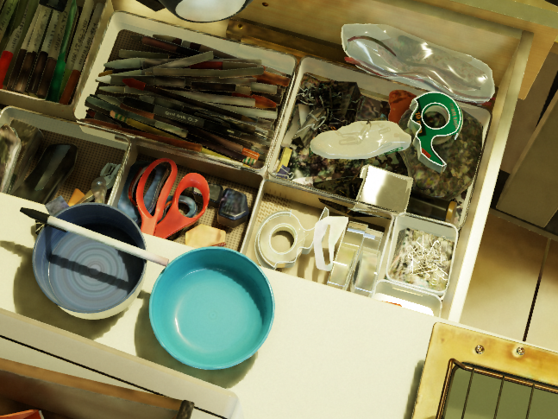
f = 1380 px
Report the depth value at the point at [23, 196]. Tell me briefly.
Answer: Somewhere near 5.0 ft.
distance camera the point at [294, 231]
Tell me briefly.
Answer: 5.1 ft from the camera.
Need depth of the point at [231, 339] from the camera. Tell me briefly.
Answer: The depth is 4.3 ft.
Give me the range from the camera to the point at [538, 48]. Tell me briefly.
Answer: Around 5.0 ft.
